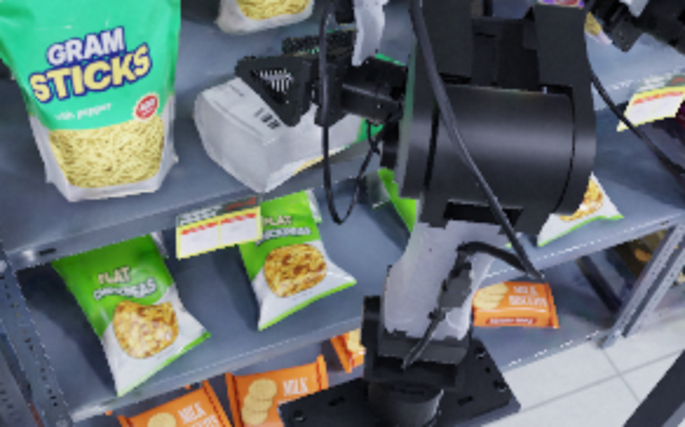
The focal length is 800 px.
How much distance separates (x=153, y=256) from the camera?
1.189 m

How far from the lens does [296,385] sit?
1539mm

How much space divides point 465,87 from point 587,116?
0.061 metres

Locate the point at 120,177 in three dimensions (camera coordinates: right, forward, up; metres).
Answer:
(-0.236, 0.842, 0.039)

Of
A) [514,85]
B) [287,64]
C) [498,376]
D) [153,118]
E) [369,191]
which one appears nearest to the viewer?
[514,85]

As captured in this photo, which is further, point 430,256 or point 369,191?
point 369,191

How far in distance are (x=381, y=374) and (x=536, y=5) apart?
1.097ft

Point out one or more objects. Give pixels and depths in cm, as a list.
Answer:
- green packet (109, 78): 76.0 cm
- price card (242, 219): 93.3 cm

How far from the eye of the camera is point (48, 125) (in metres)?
0.777

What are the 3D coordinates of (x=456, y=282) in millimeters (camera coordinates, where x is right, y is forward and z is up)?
(69, 497, -42)

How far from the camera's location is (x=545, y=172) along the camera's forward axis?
15.88 inches

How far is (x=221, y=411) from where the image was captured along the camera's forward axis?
1.520m

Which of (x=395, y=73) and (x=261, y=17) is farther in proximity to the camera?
(x=261, y=17)

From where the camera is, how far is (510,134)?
401 mm

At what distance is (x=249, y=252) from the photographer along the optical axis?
1242 millimetres

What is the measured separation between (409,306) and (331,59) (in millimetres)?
250

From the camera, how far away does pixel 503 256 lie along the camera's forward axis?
0.429 m

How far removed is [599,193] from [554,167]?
1018 millimetres
